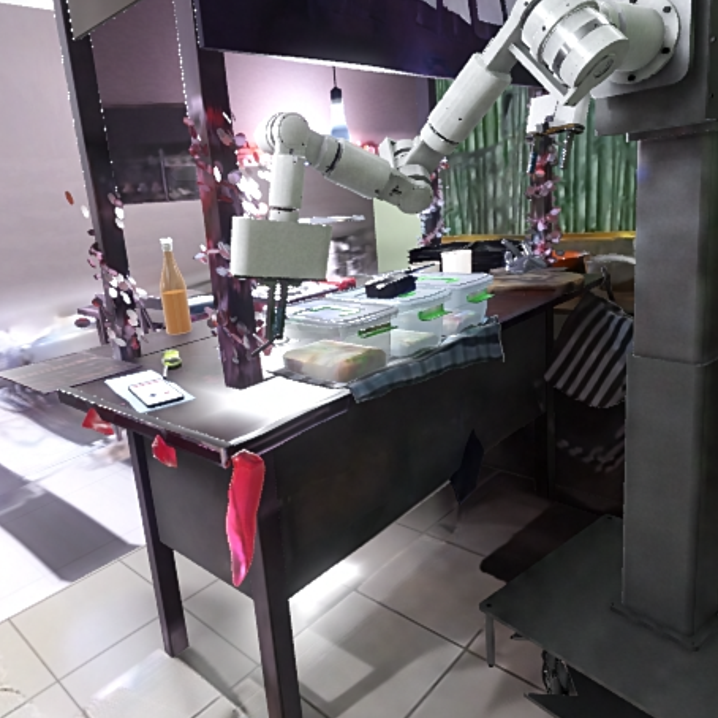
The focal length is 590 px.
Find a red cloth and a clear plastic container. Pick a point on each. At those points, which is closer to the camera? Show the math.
Red cloth: at (241, 547), depth ≈ 87.4 cm
Clear plastic container: at (318, 351), depth ≈ 114.0 cm
Comparison: 87.4 < 114.0
Closer to the camera: red cloth
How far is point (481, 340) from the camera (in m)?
1.398
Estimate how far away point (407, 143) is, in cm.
109.4
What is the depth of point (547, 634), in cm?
124.9
